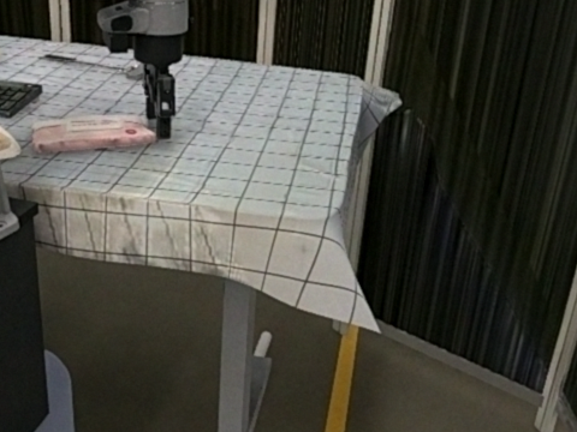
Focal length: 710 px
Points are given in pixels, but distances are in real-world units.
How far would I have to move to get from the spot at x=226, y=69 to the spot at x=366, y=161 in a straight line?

1.4 ft

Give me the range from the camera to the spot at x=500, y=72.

4.8 ft

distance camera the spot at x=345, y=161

3.6 ft

